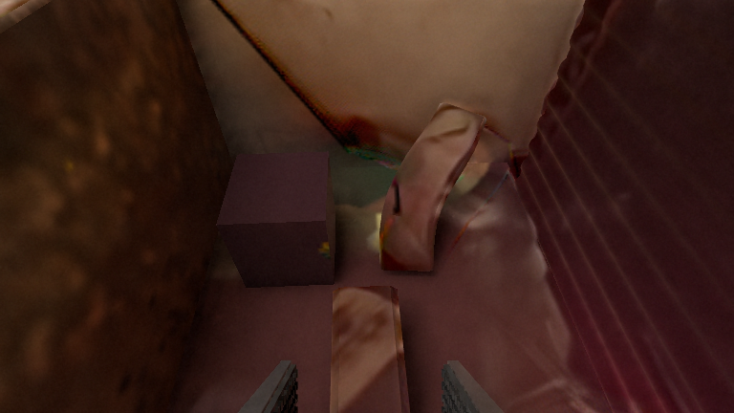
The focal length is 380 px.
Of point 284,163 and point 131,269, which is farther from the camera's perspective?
point 284,163

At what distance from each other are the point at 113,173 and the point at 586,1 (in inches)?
10.33

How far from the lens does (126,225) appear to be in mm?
177

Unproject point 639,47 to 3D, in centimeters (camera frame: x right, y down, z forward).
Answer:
(12.7, -7.4, 17.4)

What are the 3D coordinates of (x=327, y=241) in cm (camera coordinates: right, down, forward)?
(-2.3, 2.1, 22.1)

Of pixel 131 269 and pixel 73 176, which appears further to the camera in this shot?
pixel 131 269

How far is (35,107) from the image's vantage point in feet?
0.422

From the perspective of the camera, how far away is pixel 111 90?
16.7cm

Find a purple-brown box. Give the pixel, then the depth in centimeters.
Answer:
(289,249), 22.6 centimeters

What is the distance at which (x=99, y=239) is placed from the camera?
0.159 metres

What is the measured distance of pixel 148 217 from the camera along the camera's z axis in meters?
0.195

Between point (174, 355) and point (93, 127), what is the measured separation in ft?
0.445

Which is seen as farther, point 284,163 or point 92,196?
point 284,163

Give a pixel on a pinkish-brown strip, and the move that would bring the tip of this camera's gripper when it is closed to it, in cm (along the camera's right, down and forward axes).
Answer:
(410, 231), offset (2.8, -5.6, 9.7)

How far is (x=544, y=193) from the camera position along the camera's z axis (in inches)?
10.74

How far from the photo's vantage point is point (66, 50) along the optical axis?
0.142 m

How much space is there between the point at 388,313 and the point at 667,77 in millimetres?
162

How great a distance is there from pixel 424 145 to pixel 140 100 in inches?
6.80

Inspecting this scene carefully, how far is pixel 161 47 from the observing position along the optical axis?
0.210 m
